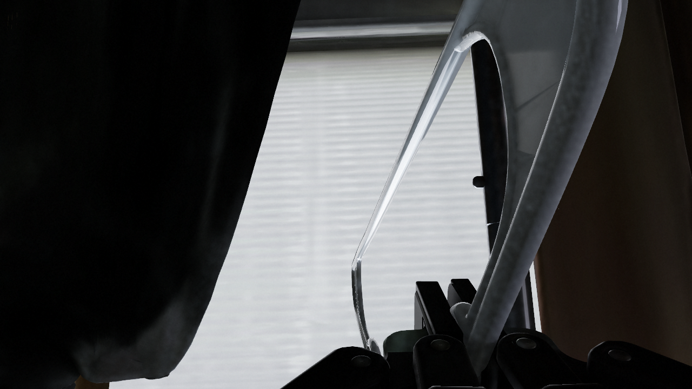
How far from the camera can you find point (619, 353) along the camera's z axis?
0.118 metres

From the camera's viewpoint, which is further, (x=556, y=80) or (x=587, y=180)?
(x=587, y=180)

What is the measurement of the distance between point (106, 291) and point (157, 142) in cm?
7.0

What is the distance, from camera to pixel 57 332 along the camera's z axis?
266 millimetres

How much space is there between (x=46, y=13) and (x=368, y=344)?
0.855ft

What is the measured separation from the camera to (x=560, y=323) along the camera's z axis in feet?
3.624

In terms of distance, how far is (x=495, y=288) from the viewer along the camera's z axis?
0.360ft

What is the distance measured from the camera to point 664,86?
1.155 meters

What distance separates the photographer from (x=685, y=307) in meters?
1.053

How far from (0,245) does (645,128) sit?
3.958 ft

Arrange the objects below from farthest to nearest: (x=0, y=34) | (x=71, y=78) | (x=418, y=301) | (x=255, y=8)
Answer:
(x=0, y=34), (x=71, y=78), (x=255, y=8), (x=418, y=301)

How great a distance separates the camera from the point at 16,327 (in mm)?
268

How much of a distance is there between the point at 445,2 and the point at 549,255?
2.257ft

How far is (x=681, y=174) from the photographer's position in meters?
1.110

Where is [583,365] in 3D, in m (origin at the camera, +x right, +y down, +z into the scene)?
(0.053, 0.038, 0.125)

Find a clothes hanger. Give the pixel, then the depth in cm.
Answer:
[537,67], 9.0 cm

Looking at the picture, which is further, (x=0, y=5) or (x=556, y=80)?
(x=0, y=5)

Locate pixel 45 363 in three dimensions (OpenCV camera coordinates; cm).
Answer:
(-14.4, 8.1, 26.7)
